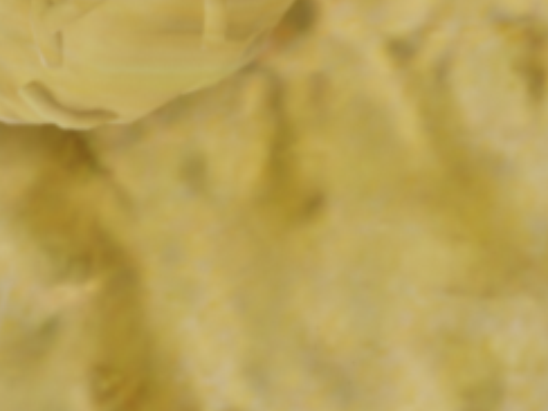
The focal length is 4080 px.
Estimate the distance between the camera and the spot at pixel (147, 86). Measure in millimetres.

397 mm

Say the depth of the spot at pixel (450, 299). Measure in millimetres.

395 mm

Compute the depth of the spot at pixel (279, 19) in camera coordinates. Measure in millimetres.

406 mm

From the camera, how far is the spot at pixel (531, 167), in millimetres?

397 mm

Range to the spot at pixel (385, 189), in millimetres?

399 mm

